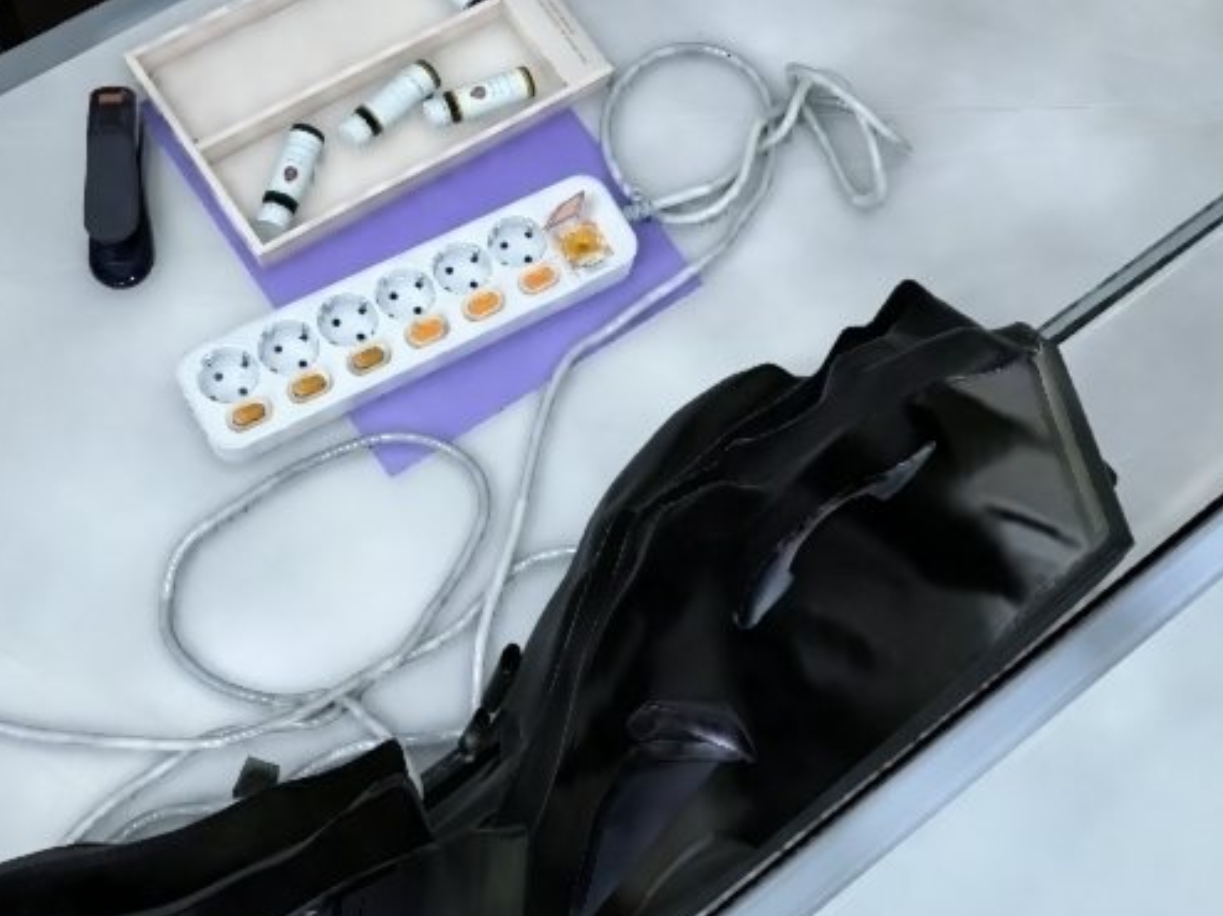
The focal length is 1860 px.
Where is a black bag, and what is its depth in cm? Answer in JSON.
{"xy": [724, 632], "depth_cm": 88.4}
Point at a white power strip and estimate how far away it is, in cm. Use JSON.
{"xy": [253, 404], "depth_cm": 119.7}
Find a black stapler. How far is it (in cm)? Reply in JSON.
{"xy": [122, 152], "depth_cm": 123.0}
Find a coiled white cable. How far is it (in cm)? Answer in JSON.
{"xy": [595, 337], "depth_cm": 128.9}
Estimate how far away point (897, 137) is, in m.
1.299
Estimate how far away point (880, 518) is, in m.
0.892
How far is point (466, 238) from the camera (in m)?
1.264
